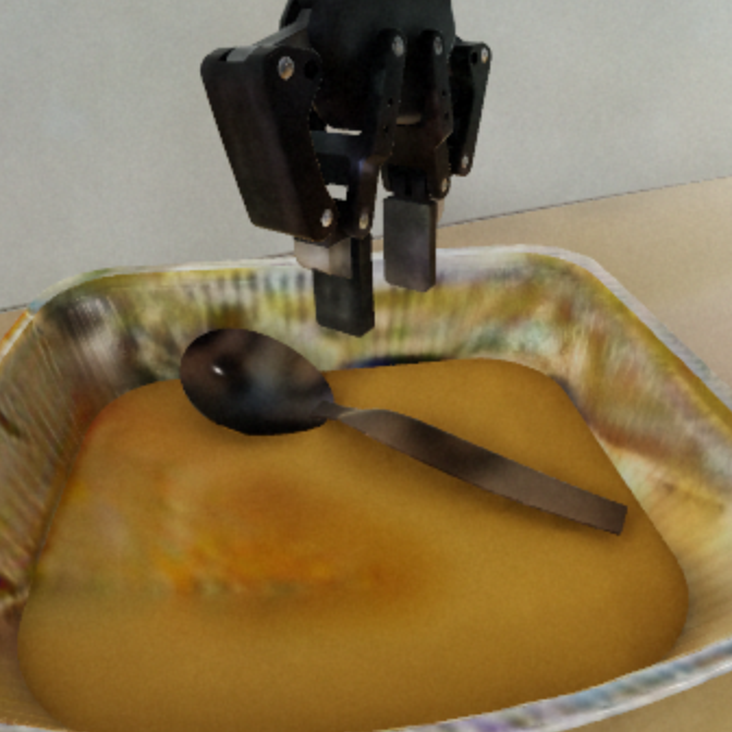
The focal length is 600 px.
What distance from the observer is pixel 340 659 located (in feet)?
0.636

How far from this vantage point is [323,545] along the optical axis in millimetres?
239

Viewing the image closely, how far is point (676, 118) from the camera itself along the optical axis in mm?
665

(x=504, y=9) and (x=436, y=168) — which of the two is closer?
(x=436, y=168)

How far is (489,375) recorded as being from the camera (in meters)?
0.335

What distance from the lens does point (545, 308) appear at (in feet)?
1.097

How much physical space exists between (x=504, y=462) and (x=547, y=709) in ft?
0.475

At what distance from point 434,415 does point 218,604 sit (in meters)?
0.147

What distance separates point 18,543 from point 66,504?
3.8cm

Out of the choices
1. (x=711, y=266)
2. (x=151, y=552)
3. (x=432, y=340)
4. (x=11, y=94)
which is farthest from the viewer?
(x=711, y=266)

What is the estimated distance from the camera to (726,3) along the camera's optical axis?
0.603m

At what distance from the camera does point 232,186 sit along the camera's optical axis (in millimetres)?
489

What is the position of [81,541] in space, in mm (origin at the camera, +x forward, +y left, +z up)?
(237, 125, -80)

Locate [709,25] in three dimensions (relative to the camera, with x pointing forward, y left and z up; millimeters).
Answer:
(609, -452, 449)

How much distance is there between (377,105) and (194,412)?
0.663 ft

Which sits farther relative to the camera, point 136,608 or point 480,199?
point 480,199

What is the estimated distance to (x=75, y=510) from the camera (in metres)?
0.252

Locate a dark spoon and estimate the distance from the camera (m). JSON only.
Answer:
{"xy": [290, 386], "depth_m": 0.321}
